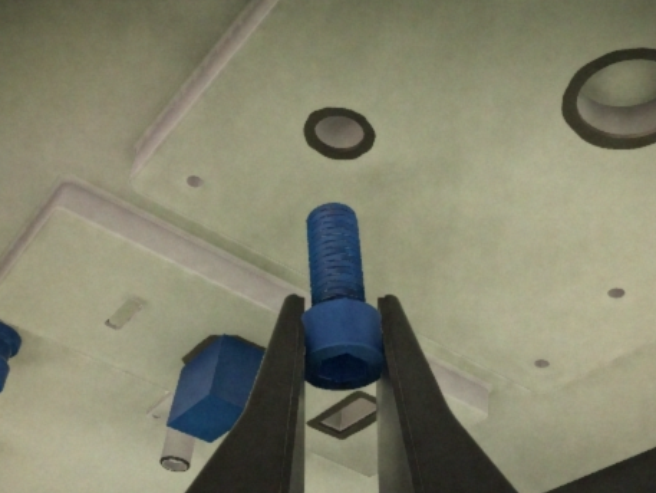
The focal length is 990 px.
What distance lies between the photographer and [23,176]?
207 mm

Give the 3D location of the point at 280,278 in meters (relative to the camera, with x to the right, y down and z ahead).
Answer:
(-0.011, 0.007, 0.224)

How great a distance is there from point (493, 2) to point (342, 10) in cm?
2.3

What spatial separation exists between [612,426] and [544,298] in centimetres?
7.0

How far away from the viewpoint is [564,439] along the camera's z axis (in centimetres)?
26.6

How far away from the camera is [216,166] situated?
18.5cm

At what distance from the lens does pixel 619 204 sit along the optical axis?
0.181 meters

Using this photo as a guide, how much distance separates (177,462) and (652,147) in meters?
0.160

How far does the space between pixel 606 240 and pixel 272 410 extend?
9.0 centimetres

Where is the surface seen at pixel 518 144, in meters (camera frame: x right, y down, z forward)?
(0.033, -0.018, 0.172)

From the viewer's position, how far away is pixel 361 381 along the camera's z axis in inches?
5.71

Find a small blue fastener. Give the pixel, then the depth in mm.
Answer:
(352, 352), 139 mm

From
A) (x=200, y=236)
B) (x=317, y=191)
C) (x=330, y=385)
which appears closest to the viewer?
(x=330, y=385)

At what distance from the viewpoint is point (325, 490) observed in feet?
1.010

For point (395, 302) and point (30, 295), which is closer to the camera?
point (395, 302)

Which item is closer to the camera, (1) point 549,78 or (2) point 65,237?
(1) point 549,78

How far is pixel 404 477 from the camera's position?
12.2 centimetres

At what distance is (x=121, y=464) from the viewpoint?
310mm
